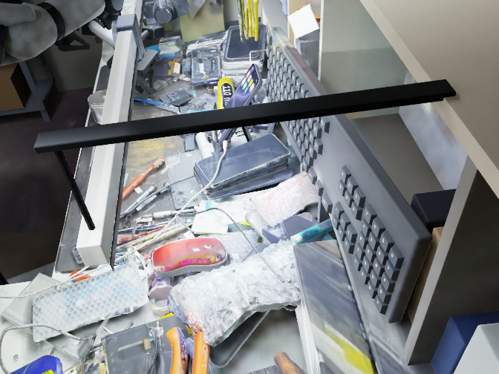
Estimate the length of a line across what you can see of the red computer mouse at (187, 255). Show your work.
Physical span ≈ 11.8 cm
Endpoints: (150, 261), (227, 250)
Span in the image = √((227 - 150)² + (261 - 250)²) = 78 px
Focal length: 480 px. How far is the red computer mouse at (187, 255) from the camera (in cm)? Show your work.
Distance = focal length · physical span / span in the image = 480 · 11.8 / 78 = 72.6 cm
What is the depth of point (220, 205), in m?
0.829
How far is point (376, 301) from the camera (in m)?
0.500
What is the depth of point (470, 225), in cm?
32.5
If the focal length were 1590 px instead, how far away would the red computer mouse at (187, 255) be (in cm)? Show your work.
Distance = focal length · physical span / span in the image = 1590 · 11.8 / 78 = 240.5 cm
